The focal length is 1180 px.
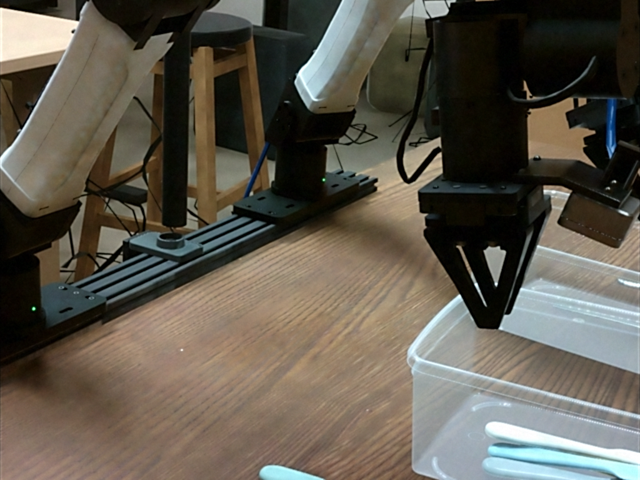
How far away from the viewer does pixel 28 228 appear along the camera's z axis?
966 mm

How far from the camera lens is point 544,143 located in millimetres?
1874

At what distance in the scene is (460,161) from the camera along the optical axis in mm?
754

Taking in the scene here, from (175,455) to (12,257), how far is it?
0.792ft

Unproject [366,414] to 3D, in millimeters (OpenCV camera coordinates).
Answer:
(39, 146, 988)

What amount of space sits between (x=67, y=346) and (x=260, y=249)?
32.6 cm

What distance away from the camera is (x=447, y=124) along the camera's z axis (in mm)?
756

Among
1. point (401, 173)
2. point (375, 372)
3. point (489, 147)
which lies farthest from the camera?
point (375, 372)

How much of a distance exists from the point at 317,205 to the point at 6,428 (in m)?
0.593

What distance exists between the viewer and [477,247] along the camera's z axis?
758mm

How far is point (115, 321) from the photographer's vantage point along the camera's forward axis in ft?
3.730

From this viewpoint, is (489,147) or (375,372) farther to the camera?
(375,372)

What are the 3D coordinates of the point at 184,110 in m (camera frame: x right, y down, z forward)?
(-0.139, -0.133, 1.215)

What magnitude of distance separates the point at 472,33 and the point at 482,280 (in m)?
0.178

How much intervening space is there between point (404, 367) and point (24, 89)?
1.624m

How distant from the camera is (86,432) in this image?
0.934 meters

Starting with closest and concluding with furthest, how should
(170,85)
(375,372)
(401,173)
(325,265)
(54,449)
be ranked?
(401,173) → (54,449) → (375,372) → (170,85) → (325,265)

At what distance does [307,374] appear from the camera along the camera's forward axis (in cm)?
105.3

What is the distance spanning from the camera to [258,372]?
3.446 ft

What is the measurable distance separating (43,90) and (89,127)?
0.206 feet

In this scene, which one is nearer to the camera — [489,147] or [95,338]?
[489,147]

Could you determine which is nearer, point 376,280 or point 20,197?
point 20,197

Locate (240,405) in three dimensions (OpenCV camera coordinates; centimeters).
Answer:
(-6.7, 13.8, 99.1)
